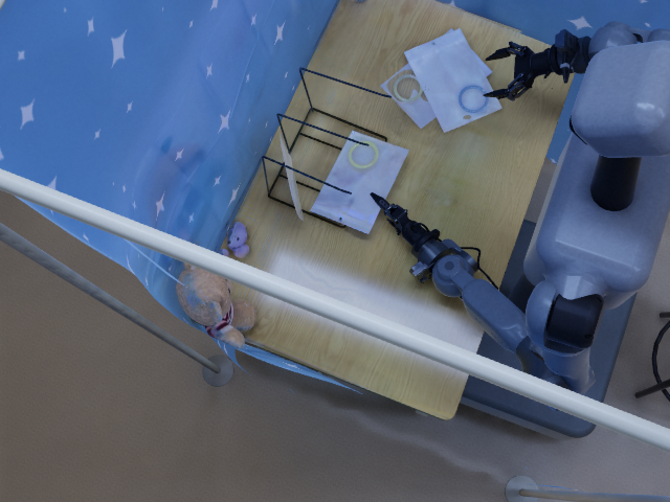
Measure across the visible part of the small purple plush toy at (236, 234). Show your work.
Physical size ≈ 8.8 cm
Opposite edges: (234, 222), (240, 258)
Apparent size = √((240 - 234)² + (258 - 222)²) = 36 px
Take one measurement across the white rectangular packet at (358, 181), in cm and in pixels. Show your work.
Physical size ≈ 23.8 cm
Opposite edges: (339, 222), (379, 139)
Apparent size = √((379 - 339)² + (222 - 139)²) = 92 px
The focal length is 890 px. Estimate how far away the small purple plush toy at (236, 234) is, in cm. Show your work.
Distance from the camera = focal length · physical size / apparent size = 890 · 8.8 / 36 = 217.6 cm
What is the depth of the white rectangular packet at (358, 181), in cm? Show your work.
Distance from the camera = focal length · physical size / apparent size = 890 · 23.8 / 92 = 230.2 cm
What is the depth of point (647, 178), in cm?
151.1
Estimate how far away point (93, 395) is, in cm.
286.2
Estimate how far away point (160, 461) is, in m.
2.795
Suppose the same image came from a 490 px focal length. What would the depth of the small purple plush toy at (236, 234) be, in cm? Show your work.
Distance from the camera = focal length · physical size / apparent size = 490 · 8.8 / 36 = 119.8 cm
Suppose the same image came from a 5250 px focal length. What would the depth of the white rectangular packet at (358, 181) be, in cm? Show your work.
Distance from the camera = focal length · physical size / apparent size = 5250 · 23.8 / 92 = 1358.2 cm
